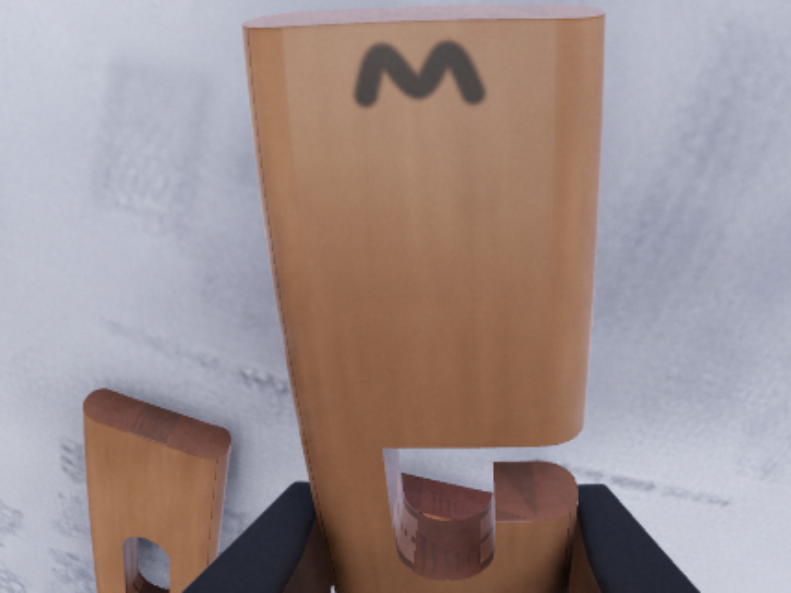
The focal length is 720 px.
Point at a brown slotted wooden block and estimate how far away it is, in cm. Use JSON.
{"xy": [492, 139], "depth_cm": 5.4}
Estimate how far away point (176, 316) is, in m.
0.114
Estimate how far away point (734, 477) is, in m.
0.127
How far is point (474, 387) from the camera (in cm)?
6.3
